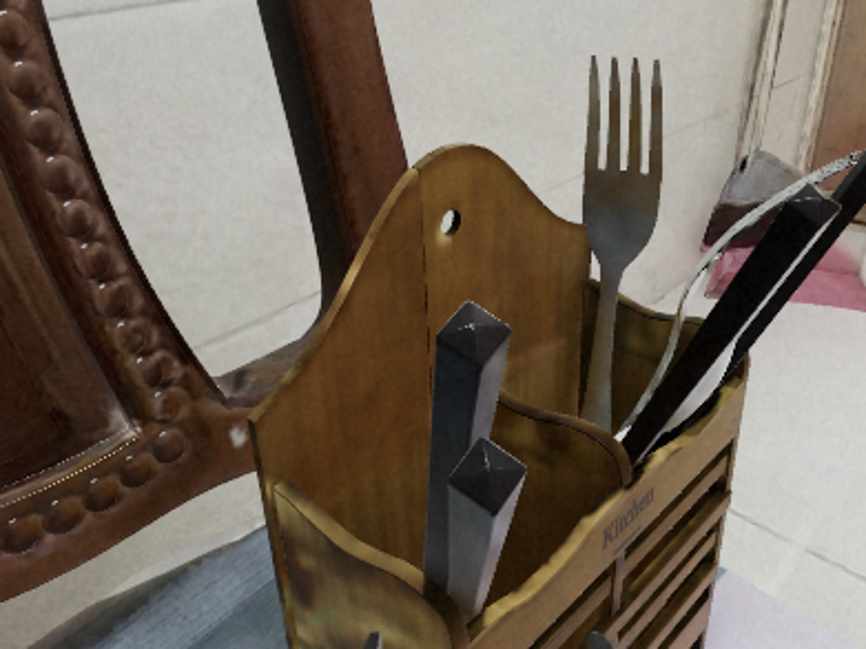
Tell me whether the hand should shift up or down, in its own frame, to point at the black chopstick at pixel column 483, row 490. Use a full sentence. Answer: To aim directly at the black chopstick at pixel column 483, row 490, the end effector must shift, in its own frame, up.
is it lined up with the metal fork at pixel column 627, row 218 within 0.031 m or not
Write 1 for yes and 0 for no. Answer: 0
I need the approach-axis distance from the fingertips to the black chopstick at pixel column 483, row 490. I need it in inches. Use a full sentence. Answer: The forward distance from the fingertips along the gripper's pointing direction to the black chopstick at pixel column 483, row 490 is 0.2 in.
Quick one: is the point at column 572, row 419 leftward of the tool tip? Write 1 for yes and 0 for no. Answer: 0
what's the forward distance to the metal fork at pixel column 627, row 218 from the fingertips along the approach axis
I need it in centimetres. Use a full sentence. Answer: Projected onto the approach axis, the distance from the fingertips to the metal fork at pixel column 627, row 218 comes to 20.0 cm.
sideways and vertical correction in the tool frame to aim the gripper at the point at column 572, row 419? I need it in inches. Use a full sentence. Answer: In the end effector's frame, pointing the fingers straight at the point at column 572, row 419 calls for a shift of 1.2 in to the right and 1.5 in down.
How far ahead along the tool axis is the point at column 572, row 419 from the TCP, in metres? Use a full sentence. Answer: The forward distance from the fingertips along the gripper's pointing direction to the point at column 572, row 419 is 0.131 m.
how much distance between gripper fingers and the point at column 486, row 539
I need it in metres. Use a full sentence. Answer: The gap between the jaw tips and the point at column 486, row 539 is about 0.016 m.
